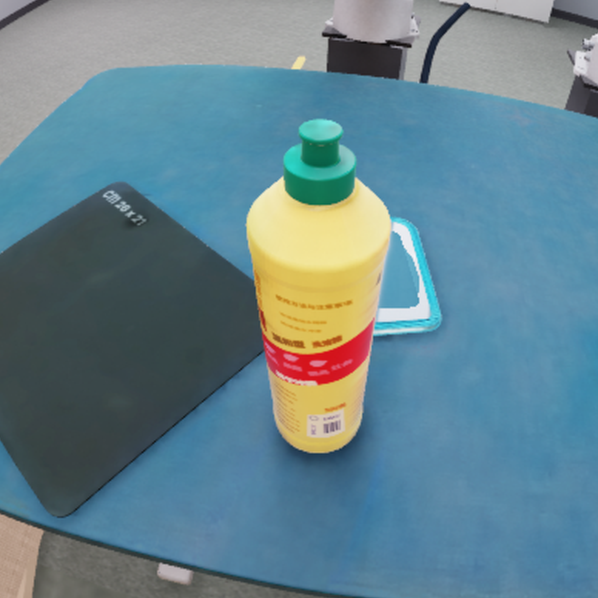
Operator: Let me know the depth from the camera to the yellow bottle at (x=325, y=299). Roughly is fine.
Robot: The depth of the yellow bottle at (x=325, y=299) is 8 in.
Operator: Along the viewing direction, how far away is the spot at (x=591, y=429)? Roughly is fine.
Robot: Seen from the camera, the spot at (x=591, y=429) lies at a depth of 13 in.
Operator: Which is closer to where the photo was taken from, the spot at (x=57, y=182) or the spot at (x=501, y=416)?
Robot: Weighing the spot at (x=57, y=182) against the spot at (x=501, y=416) for camera distance, the nearer is the spot at (x=501, y=416).
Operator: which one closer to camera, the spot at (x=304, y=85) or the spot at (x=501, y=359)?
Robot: Depth-wise, of the spot at (x=304, y=85) and the spot at (x=501, y=359), the nearer is the spot at (x=501, y=359).
